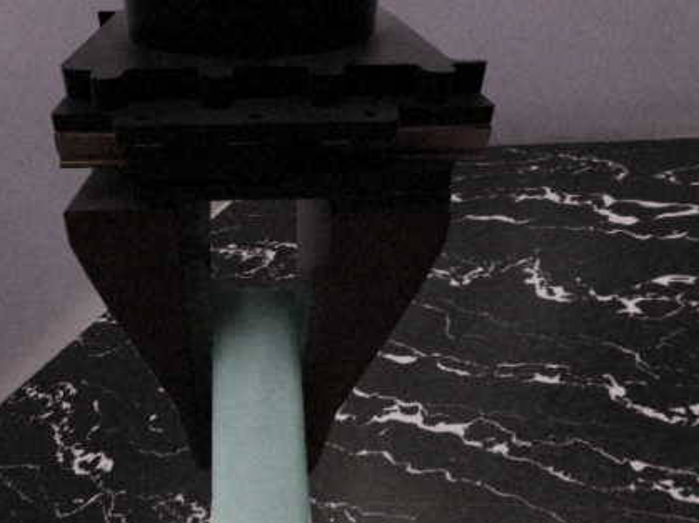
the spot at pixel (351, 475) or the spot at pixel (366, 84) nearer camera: The spot at pixel (366, 84)
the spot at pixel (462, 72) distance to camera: 11.9 cm
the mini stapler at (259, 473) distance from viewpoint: 11.5 cm
